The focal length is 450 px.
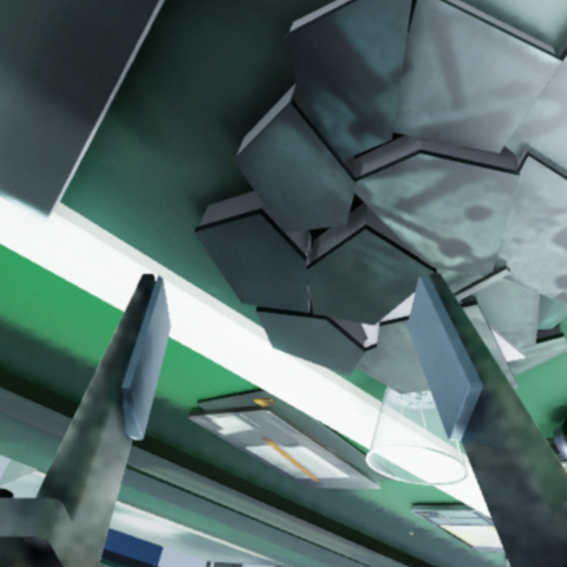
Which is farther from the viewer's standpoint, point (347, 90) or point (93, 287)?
point (93, 287)

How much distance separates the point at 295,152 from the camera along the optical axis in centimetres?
16.4

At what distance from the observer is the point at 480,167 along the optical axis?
0.513ft

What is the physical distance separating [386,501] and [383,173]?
50.6 cm

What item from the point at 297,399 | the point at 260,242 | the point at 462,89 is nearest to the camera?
the point at 462,89

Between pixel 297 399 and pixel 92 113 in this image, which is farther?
pixel 297 399

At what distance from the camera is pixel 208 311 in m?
0.276

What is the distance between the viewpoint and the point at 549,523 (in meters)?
0.084

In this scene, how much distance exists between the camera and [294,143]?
0.528ft

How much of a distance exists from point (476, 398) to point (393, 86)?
0.096m

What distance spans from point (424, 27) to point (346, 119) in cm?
3.6

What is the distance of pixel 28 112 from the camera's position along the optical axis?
0.570 feet

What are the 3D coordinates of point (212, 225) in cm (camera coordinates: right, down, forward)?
(-3.2, -2.6, 20.2)

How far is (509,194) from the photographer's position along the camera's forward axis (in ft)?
0.535

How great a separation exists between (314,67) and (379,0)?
1.05 inches

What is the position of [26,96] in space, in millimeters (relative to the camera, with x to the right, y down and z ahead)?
(-99, -72, 168)

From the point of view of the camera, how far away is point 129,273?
0.261 m
